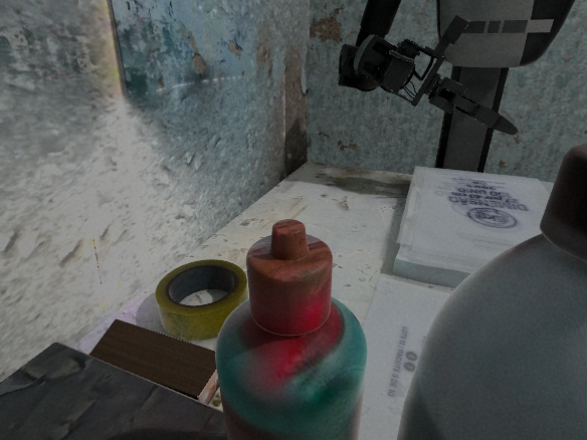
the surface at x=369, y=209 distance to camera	0.779 m
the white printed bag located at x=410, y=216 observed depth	0.665 m
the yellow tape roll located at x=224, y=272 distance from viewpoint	0.516 m
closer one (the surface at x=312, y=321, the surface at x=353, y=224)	The surface at x=312, y=321
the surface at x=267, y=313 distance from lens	0.167 m
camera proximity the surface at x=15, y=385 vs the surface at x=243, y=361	The surface at x=243, y=361
